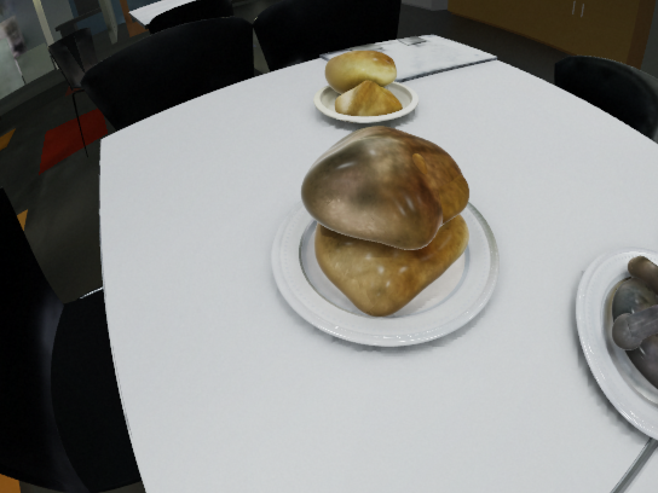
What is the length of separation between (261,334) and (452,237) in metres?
0.160

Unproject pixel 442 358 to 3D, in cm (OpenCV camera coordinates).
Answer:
(7.7, 7.7, 23.9)

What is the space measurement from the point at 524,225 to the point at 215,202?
0.310 meters

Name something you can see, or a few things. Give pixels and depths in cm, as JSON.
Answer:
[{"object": "brown bread roll", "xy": [358, 174], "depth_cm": 23.7}, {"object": "smooth golden bread", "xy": [351, 71], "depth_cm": 45.7}]

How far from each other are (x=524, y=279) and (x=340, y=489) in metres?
0.212

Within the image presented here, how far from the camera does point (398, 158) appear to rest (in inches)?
9.47

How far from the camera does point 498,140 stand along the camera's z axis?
1.378 feet

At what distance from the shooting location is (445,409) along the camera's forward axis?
8.44 inches

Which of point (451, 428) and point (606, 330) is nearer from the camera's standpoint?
point (451, 428)

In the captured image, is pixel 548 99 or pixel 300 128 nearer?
pixel 300 128

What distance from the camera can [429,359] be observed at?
0.240 m

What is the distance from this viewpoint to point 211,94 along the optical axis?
59.7 centimetres

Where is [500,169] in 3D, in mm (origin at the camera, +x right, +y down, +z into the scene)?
(190, -85, 378)

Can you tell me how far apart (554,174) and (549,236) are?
10.9 centimetres

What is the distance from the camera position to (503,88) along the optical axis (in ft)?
1.746

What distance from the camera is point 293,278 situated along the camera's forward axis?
0.287 m

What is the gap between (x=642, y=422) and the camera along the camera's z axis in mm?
168

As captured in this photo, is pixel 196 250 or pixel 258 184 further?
pixel 258 184
